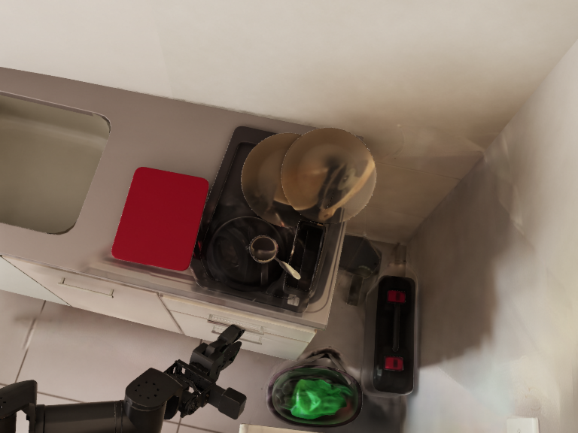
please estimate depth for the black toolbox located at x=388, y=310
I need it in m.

Approx. 1.95 metres.

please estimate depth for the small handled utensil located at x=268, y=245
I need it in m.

Approx. 1.31 metres.

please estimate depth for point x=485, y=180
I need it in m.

Approx. 1.49 metres.

